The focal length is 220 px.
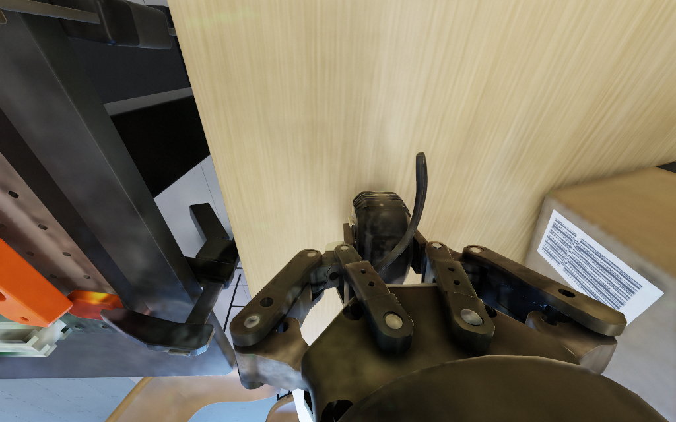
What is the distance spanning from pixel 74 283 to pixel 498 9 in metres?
0.354

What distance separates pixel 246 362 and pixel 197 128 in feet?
1.113

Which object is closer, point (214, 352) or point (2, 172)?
point (2, 172)

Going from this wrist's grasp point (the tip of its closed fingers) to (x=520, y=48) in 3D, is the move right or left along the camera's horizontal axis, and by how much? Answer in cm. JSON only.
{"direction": "right", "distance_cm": 7.9}

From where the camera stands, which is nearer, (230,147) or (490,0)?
(490,0)

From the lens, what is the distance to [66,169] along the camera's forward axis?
0.140m

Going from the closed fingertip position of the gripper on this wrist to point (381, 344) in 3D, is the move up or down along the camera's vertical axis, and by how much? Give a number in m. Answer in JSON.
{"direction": "down", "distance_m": 0.024}

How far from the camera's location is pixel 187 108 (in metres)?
0.295

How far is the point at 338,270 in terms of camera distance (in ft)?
0.393

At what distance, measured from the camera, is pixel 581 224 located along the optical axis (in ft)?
0.524

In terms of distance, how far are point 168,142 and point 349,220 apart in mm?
246

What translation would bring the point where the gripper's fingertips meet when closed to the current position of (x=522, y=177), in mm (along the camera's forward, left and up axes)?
(8, -121, 45)

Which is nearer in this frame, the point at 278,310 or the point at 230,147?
the point at 278,310

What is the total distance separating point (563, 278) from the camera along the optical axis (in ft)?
0.613

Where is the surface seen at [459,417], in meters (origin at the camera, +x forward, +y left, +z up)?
(0.032, -0.018, -0.030)

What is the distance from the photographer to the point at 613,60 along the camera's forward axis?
0.137 meters

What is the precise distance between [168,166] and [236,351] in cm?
26.7

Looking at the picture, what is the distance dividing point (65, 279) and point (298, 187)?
20.3 centimetres

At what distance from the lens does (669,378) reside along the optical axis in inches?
5.02

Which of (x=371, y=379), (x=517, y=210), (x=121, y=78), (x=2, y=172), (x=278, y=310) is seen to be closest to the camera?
(x=371, y=379)

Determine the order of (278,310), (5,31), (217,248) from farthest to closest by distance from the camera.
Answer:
(217,248) → (5,31) → (278,310)

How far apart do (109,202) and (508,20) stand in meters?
0.276

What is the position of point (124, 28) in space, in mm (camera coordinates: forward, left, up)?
(125, 121, 103)

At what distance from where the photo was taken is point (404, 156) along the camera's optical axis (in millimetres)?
169

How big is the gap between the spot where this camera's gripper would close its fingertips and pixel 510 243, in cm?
15.3

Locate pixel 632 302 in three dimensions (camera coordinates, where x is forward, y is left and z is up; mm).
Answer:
(138, -183, -57)

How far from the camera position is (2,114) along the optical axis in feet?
0.396
